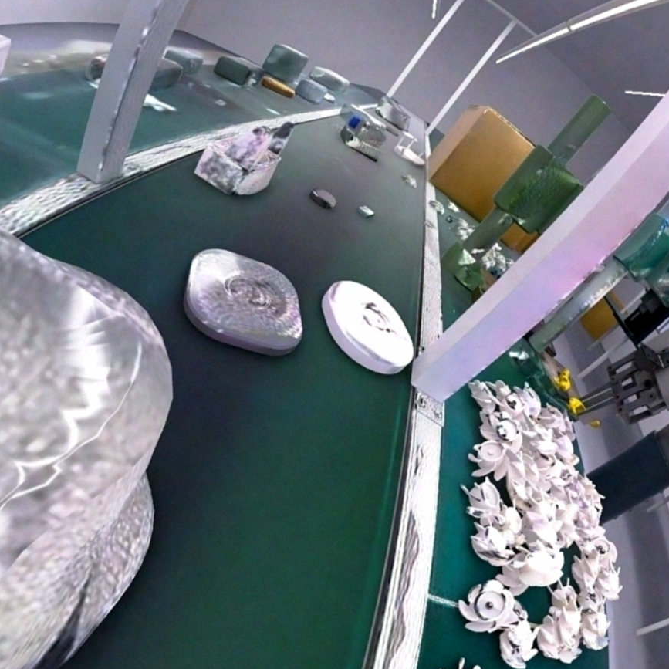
For this image, determine the depth of the green machine column seen at [535, 180].
Answer: Maybe 0.575 m.
For this image, determine the depth of the grey lid seen at [228, 288].
Answer: Maybe 0.328 m.
For this image, determine the depth of the white fan seen at [599, 629].
Answer: Maybe 0.234 m.
